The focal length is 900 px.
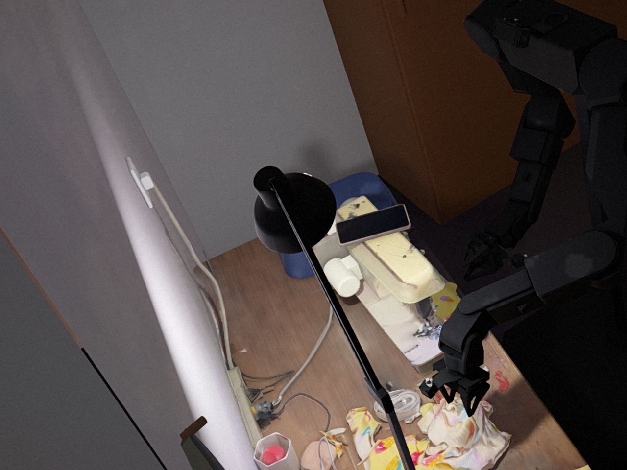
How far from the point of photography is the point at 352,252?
84.82 inches

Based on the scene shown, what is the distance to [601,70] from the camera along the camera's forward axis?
1.723 metres

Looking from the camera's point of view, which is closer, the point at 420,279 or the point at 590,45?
the point at 590,45

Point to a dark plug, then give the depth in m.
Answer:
(253, 397), 2.168 m

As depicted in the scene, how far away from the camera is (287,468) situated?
1.932 metres

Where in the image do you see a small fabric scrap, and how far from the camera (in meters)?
(338, 444), 2.001 meters

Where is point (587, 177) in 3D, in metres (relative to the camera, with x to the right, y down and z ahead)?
(0.681, -0.142, 2.233)

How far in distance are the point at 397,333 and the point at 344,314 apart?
0.779 m

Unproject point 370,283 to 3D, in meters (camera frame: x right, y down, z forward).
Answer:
(0.140, 0.120, 2.228)

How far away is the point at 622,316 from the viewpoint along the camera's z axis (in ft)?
8.247

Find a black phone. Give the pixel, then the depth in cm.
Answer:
(388, 221), 207.6 cm

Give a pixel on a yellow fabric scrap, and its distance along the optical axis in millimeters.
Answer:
(359, 423), 1997 millimeters

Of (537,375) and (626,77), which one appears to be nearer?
(626,77)

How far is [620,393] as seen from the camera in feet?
8.105

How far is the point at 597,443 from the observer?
237.7 cm

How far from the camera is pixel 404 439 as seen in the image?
1.454 metres

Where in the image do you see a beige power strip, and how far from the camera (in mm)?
(235, 376), 2198 mm

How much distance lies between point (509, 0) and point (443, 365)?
82.7 centimetres

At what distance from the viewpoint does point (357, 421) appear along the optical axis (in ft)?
6.575

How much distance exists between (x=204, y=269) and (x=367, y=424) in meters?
0.626

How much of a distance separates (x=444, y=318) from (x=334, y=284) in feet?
0.921
